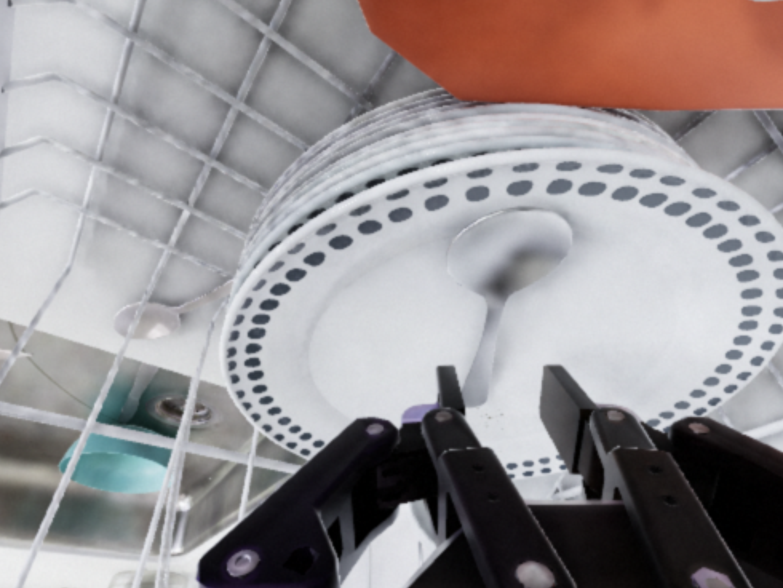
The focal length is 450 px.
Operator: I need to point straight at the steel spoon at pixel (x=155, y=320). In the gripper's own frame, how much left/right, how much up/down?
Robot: Left: 217 millimetres, down: 22 millimetres.
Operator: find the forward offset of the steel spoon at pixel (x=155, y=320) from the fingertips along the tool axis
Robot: About 145 millimetres.
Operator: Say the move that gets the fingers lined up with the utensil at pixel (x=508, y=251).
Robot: Right: 5 millimetres, up: 47 millimetres.
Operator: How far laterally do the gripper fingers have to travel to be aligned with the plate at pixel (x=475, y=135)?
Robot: Left: 12 millimetres.
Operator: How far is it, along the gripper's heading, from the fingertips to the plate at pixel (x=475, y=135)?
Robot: About 10 millimetres.
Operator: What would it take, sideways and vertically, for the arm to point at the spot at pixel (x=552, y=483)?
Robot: Right: 81 millimetres, down: 160 millimetres.
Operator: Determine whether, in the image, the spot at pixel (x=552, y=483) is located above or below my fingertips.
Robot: Below.
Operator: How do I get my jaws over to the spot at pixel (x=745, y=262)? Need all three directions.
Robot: Right: 93 millimetres, up: 44 millimetres, forward: 20 millimetres.
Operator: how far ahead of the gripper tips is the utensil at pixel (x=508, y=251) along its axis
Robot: About 24 millimetres.
